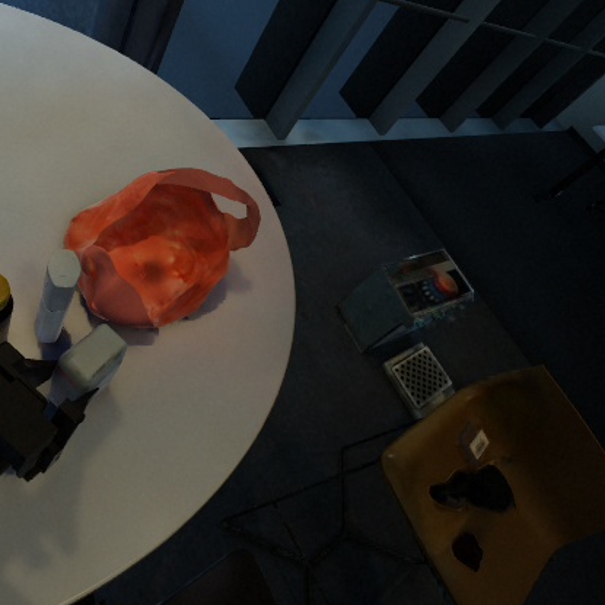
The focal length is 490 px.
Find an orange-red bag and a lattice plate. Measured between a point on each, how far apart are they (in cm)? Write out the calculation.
Orange-red bag: at (150, 276), depth ≈ 66.5 cm
Lattice plate: at (407, 375), depth ≈ 225.7 cm
Gap in the image plane ≈ 90.0 cm
Depth gap = 225.7 - 66.5 = 159.2 cm
Straight-line distance = √(gap in the image plane² + depth gap²) = √(90.0² + 159.2²) = 182.9 cm
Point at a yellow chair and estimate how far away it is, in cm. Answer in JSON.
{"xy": [551, 440], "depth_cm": 121.7}
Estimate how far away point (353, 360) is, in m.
2.205
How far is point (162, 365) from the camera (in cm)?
59.9
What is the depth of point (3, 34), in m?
0.806
